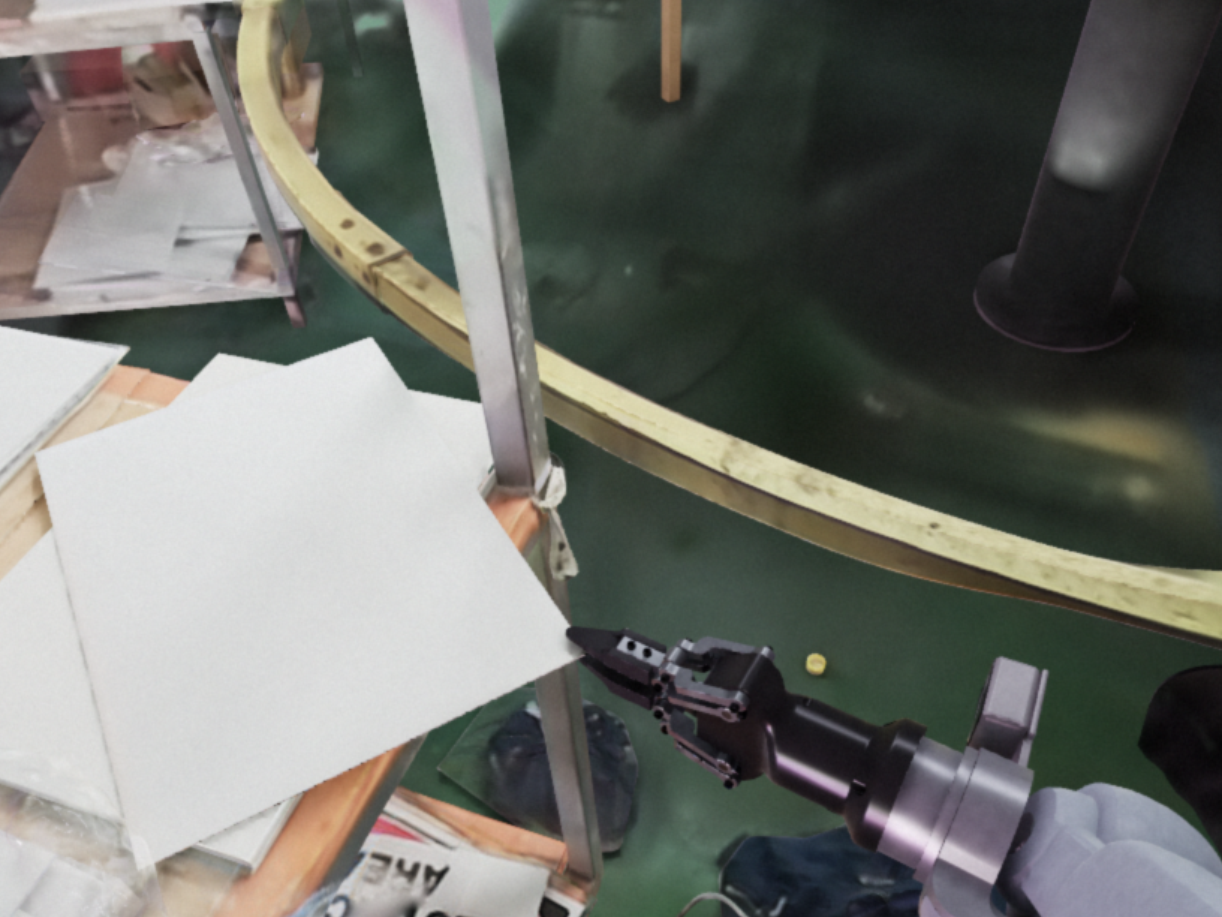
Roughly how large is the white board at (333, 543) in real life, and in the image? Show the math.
Physical size ≈ 25.1 cm
Edge pixels: (87, 662), (468, 478)
Size in the image = √((468 − 87)² + (662 − 478)²) = 423 px
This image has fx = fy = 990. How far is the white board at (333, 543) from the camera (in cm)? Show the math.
Depth = focal length × physical size / size in the image = 990 × 25.1 / 423 = 58.7 cm
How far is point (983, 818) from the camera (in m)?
0.452
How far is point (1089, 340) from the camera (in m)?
1.935
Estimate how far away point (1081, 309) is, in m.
1.952
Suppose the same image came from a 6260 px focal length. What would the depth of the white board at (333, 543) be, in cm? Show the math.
Depth = focal length × physical size / size in the image = 6260 × 25.1 / 423 = 371.5 cm
